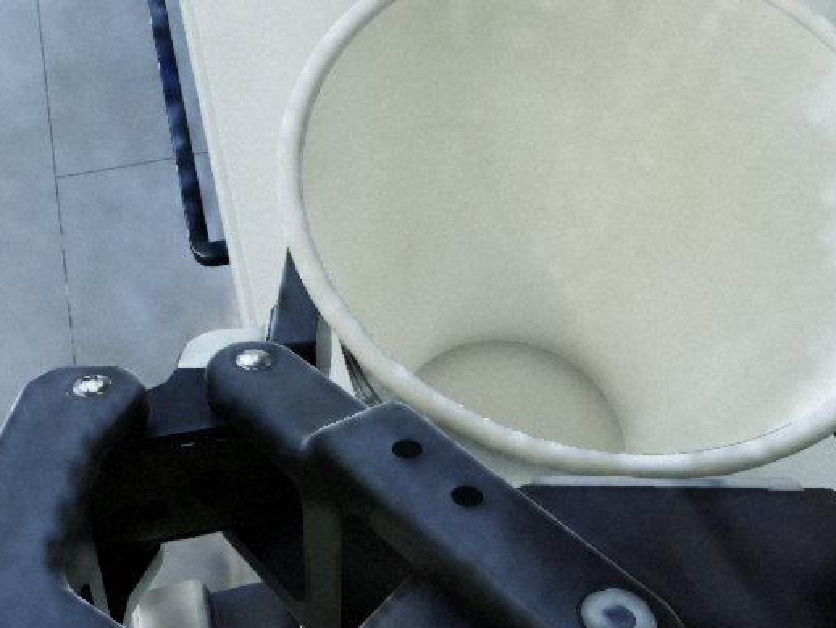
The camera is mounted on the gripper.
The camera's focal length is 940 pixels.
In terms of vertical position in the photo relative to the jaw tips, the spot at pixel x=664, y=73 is further up.
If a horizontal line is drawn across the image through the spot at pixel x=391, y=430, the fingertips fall above it.
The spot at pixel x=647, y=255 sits 3.1 centimetres from the gripper's fingertips.
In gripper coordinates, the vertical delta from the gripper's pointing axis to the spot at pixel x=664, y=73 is 3.4 centimetres up.
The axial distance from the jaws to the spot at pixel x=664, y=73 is 0.6 centimetres.
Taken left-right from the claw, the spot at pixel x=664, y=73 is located 1.8 centimetres right.
